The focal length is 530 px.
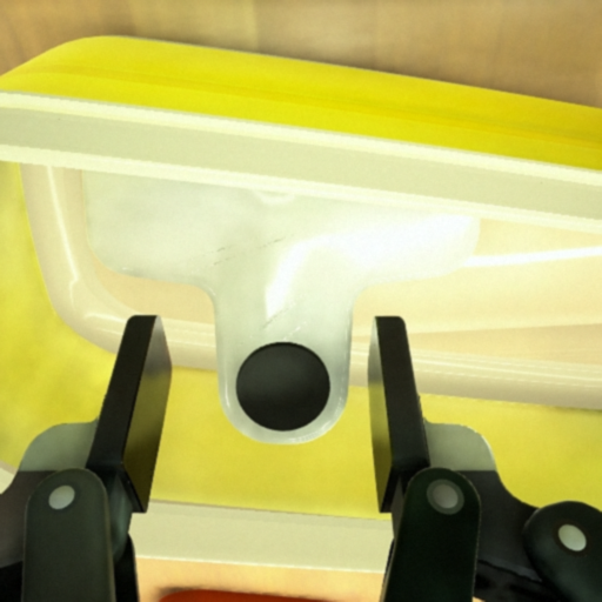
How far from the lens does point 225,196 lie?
4.47 inches

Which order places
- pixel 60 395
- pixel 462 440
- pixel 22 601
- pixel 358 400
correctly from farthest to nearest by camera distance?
pixel 358 400
pixel 60 395
pixel 462 440
pixel 22 601

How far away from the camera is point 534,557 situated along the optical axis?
0.080 m

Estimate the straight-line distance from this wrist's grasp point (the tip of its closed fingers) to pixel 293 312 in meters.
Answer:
0.013

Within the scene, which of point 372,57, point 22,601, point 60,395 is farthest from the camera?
point 60,395

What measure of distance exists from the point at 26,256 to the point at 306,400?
0.268 feet

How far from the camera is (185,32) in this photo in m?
0.116

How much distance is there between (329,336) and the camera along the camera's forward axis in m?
0.121

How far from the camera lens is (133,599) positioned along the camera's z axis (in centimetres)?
9.5

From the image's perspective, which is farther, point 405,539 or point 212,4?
point 212,4

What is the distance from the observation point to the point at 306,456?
0.528 ft

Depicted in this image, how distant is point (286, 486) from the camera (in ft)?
0.505

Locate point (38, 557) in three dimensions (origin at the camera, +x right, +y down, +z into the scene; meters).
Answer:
(-0.038, 0.038, 0.078)

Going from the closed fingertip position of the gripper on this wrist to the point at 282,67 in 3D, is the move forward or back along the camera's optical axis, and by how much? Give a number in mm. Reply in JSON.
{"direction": "back", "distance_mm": 25}

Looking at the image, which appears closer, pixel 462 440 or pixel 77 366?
pixel 462 440

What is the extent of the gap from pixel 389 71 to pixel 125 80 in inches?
2.51

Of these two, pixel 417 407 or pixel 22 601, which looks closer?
pixel 22 601

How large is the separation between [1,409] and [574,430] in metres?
0.176

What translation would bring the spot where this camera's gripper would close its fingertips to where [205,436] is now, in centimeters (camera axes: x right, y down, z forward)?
(-2.1, 3.2, 3.1)

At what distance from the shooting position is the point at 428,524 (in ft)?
0.268

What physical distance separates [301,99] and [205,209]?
36 millimetres

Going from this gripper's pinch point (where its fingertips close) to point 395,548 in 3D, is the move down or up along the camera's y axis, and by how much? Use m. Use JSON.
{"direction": "down", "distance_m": 0.029}

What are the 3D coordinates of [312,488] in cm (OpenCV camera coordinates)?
(0.3, 5.4, 15.5)

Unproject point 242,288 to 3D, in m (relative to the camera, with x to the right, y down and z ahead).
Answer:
(-0.013, -0.003, 0.118)

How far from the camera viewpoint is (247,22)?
0.377 feet

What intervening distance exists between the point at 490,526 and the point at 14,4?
13.7cm

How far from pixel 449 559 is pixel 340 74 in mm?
88
